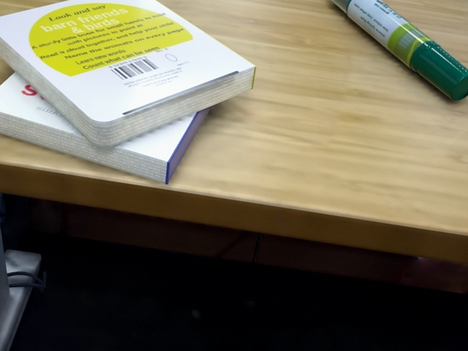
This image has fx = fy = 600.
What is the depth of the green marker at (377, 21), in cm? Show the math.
Actual size ≈ 1.9 cm
Edges: (369, 33), (389, 7)
Size in the image = √((389 - 369)² + (33 - 7)²) = 33 px
Depth = focal length · actual size / size in the image = 600 · 1.9 / 33 = 34.5 cm
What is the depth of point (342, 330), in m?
1.335
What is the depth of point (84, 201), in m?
0.267
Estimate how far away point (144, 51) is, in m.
0.285
